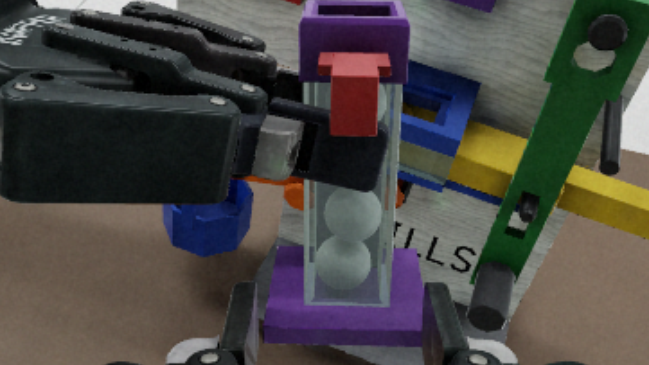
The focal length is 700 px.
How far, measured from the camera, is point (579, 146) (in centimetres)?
36.2

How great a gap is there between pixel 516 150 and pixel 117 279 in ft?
1.05

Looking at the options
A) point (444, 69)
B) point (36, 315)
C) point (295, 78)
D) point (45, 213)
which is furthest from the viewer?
point (45, 213)

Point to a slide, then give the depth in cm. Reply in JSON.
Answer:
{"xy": [631, 204], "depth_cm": 39.3}

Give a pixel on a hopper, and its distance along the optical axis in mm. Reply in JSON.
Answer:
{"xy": [356, 72], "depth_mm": 178}

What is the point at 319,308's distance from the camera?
0.792ft

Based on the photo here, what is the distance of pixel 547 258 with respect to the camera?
0.63 metres

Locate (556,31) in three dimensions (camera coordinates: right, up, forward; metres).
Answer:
(0.132, 0.086, 0.402)

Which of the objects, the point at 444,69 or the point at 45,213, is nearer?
the point at 444,69

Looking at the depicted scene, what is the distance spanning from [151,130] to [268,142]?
37 millimetres

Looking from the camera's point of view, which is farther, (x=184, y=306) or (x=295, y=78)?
(x=184, y=306)

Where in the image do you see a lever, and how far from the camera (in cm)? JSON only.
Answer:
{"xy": [563, 142], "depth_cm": 36.4}

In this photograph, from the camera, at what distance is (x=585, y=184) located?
1.311 feet

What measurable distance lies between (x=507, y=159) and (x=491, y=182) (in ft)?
0.06

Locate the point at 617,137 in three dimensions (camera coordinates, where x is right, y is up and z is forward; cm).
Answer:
(15.7, 2.4, 37.7)

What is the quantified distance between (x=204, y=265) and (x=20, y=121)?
416 millimetres

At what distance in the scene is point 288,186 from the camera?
1.513 ft

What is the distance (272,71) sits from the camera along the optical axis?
0.24 metres

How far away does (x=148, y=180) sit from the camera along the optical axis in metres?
0.18

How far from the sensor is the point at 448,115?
1.328 ft
